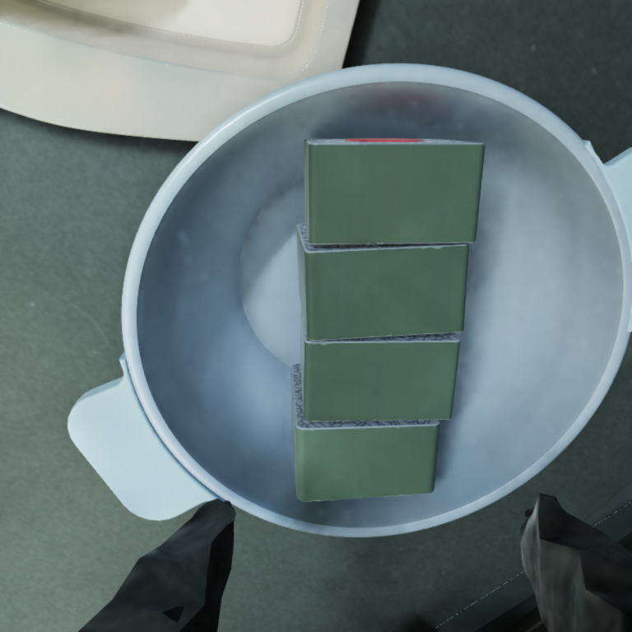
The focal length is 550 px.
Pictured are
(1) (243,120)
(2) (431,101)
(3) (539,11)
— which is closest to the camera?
(1) (243,120)

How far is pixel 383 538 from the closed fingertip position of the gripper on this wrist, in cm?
12.6

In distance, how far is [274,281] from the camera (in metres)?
0.175

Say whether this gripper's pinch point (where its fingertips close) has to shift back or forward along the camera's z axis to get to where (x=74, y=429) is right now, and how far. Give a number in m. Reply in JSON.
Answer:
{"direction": "forward", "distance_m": 0.029}

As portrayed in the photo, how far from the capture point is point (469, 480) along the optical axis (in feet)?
0.510

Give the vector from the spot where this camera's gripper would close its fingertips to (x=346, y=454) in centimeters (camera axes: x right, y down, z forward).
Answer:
(-0.4, -0.2, 3.1)

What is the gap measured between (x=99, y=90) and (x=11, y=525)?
15.9 cm

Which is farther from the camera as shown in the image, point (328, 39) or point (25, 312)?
point (25, 312)

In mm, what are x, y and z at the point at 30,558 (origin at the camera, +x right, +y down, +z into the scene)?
(-109, 92, 209)

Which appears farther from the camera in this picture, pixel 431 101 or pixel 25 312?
pixel 25 312

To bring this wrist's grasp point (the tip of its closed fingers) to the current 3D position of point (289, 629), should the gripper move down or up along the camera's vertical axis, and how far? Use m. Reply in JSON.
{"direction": "down", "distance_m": 0.096}

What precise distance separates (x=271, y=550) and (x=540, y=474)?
0.109 m

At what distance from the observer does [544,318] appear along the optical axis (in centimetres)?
16.2

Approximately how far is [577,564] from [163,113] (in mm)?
138

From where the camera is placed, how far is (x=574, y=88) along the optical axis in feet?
0.540

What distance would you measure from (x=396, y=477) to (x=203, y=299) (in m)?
0.074

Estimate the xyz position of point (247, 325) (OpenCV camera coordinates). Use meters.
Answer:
(-0.022, 0.003, 0.178)

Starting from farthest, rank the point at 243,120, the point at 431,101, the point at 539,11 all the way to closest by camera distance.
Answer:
the point at 539,11, the point at 431,101, the point at 243,120

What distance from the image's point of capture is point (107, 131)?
0.148 meters

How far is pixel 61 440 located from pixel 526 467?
153 millimetres

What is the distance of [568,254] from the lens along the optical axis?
0.149 metres

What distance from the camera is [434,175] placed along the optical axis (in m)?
0.115

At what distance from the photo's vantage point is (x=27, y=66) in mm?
141

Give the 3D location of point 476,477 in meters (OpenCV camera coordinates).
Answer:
(0.045, 0.046, 0.155)

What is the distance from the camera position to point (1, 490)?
198 mm

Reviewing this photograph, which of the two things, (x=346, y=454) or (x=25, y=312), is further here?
(x=25, y=312)

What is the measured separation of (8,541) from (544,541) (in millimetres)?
197
